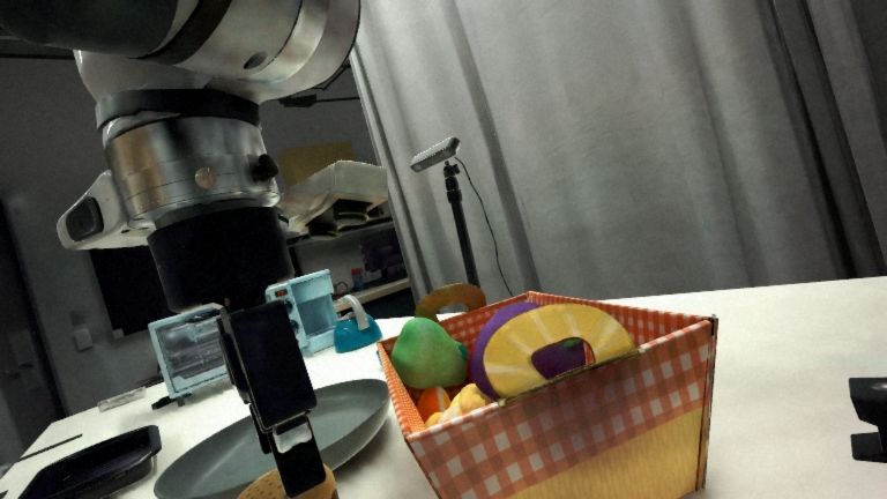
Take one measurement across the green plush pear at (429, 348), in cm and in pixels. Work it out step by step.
Real size ≈ 6.1 cm
Opposite edges: (428, 319), (431, 386)
Size in the image = √((431 - 428)² + (386 - 319)²) = 67 px
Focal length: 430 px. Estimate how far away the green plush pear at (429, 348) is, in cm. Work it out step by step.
Distance = focal length · real size / size in the image = 430 · 6.1 / 67 = 39.1 cm
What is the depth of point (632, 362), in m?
0.22
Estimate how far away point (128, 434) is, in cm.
71.6
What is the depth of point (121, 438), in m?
0.71
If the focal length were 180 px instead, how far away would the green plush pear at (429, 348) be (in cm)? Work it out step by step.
Distance = focal length · real size / size in the image = 180 · 6.1 / 67 = 16.4 cm
